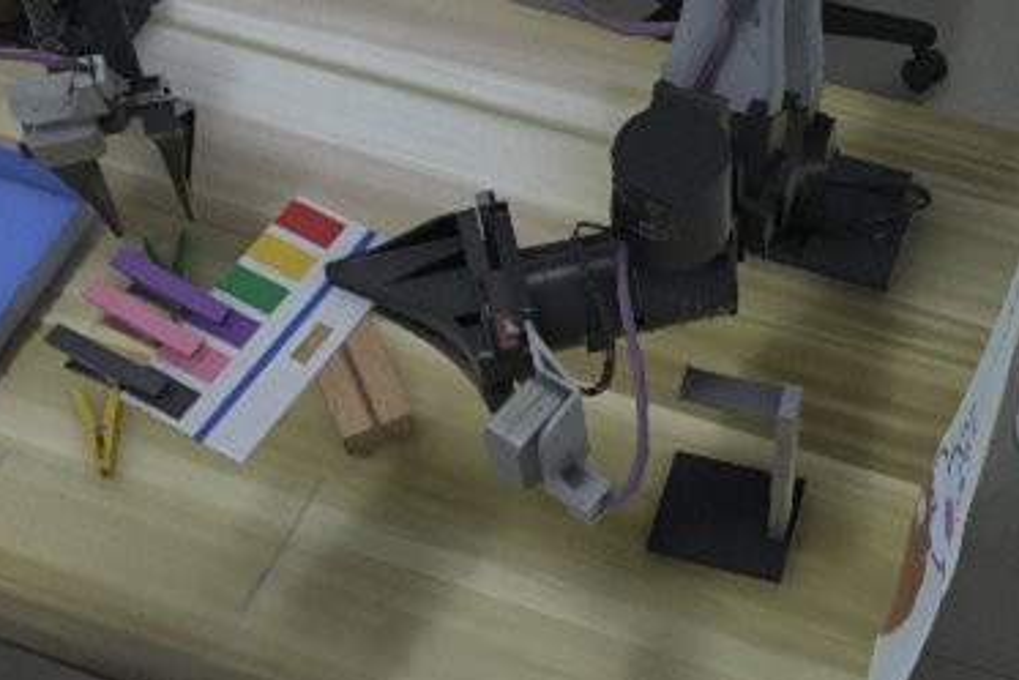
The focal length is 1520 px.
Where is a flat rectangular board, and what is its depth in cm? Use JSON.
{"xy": [280, 268], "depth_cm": 82.0}
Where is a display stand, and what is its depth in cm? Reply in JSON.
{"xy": [752, 520], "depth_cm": 99.1}
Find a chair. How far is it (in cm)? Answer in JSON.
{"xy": [878, 25], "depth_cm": 206.4}
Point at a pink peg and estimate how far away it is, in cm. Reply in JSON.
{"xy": [137, 329], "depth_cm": 79.7}
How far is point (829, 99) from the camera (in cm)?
116.8
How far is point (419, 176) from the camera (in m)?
1.132
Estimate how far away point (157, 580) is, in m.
0.980
